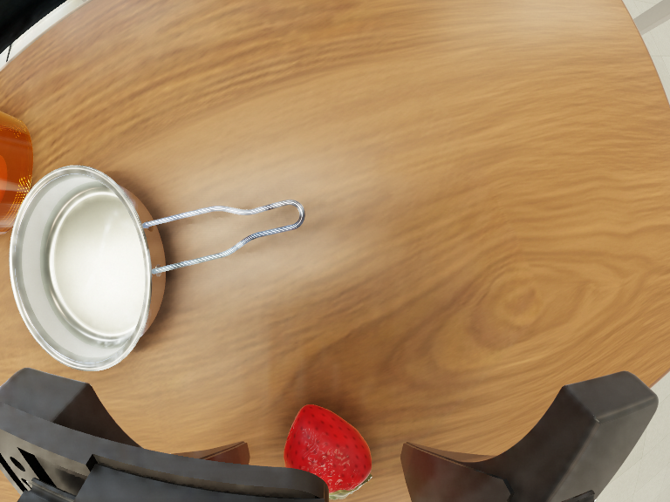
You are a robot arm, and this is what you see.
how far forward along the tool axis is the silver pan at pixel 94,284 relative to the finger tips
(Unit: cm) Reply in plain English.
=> Counting only the direction the gripper points, the silver pan is ahead of the jaw tips by 3.7 centimeters.
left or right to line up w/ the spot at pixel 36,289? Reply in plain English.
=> To line up with the spot at pixel 36,289, the gripper must shift left.
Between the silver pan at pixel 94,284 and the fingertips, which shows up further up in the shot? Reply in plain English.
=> In the shot, the silver pan at pixel 94,284 appears further up.
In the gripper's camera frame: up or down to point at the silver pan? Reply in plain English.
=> From the wrist cam's viewpoint, getting the tool on the silver pan means going up.
